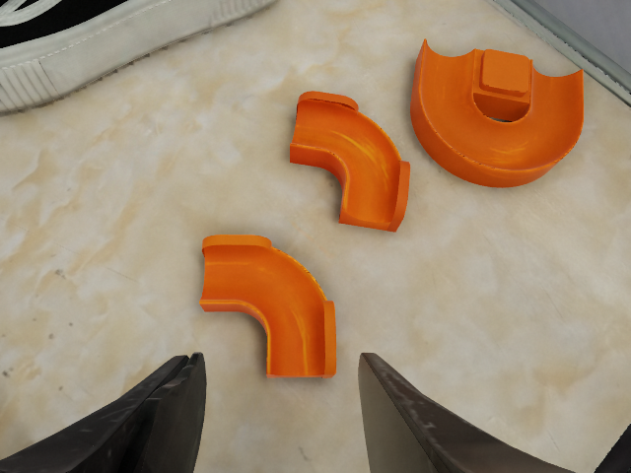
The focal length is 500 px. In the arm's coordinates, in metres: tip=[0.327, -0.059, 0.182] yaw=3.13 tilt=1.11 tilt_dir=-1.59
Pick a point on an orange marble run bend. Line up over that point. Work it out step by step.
Orange marble run bend: at (279, 284)
Where the gripper would land: (283, 383)
Offset right in the picture ≈ -0.003 m
Offset up in the picture ≈ 0.047 m
Picture right, in the arm's axes = (cos(yaw), sin(yaw)) = (cos(3.13), sin(3.13)) = (-1.000, 0.012)
Picture up, in the arm's axes = (-sin(yaw), cos(yaw)) = (-0.012, -1.000)
Move = offset right · picture right + offset up · picture up = -0.003 · (-1.000, 0.012) + 0.047 · (-0.012, -1.000) = (0.002, -0.047) m
New position = tip + move = (0.327, -0.059) + (0.002, -0.047) = (0.329, -0.106) m
Distance to move = √(0.002² + (-0.047)²) = 0.047 m
Lined up before the move (within 0.02 m)? 0.047 ≥ 0.02, so no
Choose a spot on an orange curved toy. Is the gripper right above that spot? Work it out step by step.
Orange curved toy: at (475, 93)
Where the gripper would land: (283, 383)
Offset right in the picture ≈ 0.107 m
Offset up in the picture ≈ 0.155 m
Picture right, in the arm's axes = (cos(yaw), sin(yaw)) = (cos(3.13), sin(3.13)) = (-1.000, 0.012)
Picture up, in the arm's axes = (-sin(yaw), cos(yaw)) = (-0.012, -1.000)
Move = offset right · picture right + offset up · picture up = 0.107 · (-1.000, 0.012) + 0.155 · (-0.012, -1.000) = (-0.109, -0.154) m
New position = tip + move = (0.327, -0.059) + (-0.109, -0.154) = (0.218, -0.213) m
Distance to move = √((-0.109)² + (-0.154)²) = 0.189 m
Lined up (within 0.02 m)? 0.189 ≥ 0.02, so no
